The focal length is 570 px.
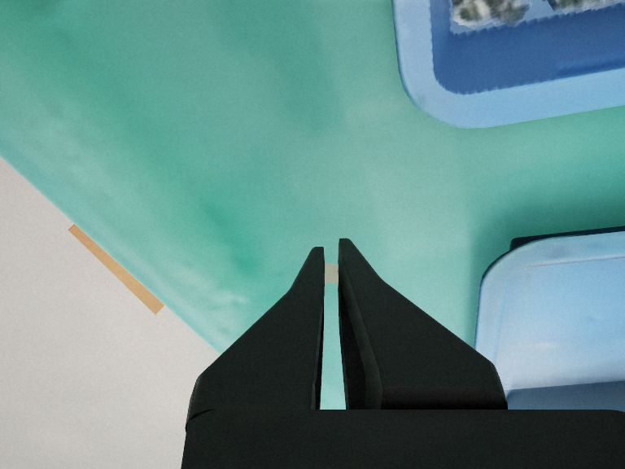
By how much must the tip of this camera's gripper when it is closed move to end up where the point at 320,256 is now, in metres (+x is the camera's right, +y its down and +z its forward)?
(-0.003, -0.001, -0.014)

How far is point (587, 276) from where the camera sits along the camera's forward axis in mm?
225

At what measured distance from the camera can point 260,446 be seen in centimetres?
8.4

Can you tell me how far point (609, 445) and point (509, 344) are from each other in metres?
0.19

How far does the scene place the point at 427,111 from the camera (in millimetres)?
144

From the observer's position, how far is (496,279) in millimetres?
197

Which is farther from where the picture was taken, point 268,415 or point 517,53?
point 517,53

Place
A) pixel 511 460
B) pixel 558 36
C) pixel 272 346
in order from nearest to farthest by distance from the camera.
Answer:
pixel 511 460 → pixel 272 346 → pixel 558 36

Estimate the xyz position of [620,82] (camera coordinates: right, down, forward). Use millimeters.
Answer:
(75, -37, 138)

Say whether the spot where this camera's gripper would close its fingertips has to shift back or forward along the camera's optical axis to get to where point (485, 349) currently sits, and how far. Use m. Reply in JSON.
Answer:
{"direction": "forward", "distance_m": 0.067}

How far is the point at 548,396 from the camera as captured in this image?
0.29 meters

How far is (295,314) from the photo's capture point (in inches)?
4.59

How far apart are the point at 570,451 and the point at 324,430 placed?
0.118 feet

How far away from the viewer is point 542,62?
13.9 centimetres

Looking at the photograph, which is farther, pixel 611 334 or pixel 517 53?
pixel 611 334

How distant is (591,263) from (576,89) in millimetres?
101

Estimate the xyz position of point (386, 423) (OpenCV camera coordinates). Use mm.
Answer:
(11, 29, 86)

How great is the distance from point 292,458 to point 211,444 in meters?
0.01

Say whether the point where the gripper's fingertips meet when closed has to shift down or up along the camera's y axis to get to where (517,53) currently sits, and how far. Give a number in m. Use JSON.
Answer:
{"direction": "up", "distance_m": 0.052}

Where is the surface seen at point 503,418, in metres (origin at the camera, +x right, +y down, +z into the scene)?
(0.029, 0.028, 0.087)

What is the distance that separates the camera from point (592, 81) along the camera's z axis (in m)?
0.14

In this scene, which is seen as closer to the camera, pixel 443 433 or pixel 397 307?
pixel 443 433

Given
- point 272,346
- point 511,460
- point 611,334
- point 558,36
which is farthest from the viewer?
point 611,334

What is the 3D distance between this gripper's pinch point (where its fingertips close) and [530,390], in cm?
18.6

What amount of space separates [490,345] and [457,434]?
0.508ft

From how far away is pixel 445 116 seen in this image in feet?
0.48

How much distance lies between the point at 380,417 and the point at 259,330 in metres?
0.03
